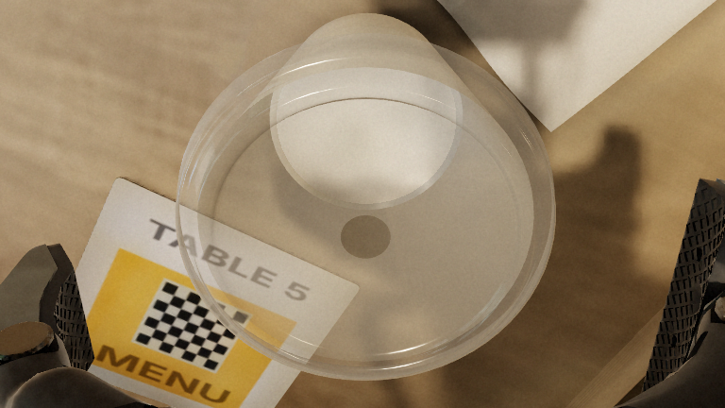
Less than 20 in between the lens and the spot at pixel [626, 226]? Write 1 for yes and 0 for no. 1
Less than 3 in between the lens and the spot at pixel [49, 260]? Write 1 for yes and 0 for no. 0
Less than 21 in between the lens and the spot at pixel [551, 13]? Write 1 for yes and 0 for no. 1
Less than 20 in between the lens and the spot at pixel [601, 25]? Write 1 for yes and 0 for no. 1
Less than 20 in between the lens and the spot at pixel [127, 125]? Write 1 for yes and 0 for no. 1
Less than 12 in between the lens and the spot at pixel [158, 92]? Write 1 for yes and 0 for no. 1
